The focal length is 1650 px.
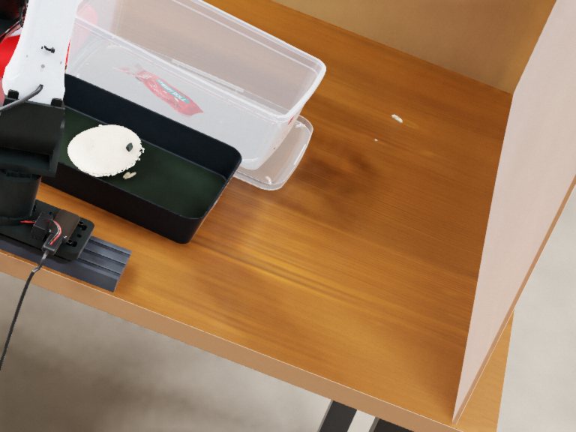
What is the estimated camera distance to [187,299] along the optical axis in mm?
1876

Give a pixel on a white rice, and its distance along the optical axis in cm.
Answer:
(97, 143), 203.6 cm

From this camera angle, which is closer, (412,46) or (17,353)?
(412,46)

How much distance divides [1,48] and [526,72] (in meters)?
0.78

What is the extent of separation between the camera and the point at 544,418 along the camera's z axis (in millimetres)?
3176

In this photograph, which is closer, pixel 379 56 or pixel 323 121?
pixel 323 121

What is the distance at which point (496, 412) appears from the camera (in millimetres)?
1886

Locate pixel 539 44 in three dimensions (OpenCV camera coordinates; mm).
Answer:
(369, -251, 2420)

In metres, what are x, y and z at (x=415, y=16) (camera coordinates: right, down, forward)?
(0.192, -0.300, 2.486)

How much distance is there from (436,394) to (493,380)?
0.298ft

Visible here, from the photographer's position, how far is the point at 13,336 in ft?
9.49

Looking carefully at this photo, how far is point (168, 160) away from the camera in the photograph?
2.08 metres

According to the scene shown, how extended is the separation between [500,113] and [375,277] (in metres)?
0.53

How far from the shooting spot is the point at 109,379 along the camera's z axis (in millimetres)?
2882

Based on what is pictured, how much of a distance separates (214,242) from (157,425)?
92.0 centimetres

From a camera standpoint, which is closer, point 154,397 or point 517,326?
point 154,397

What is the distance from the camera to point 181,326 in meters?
1.84

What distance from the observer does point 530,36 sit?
8.089 ft
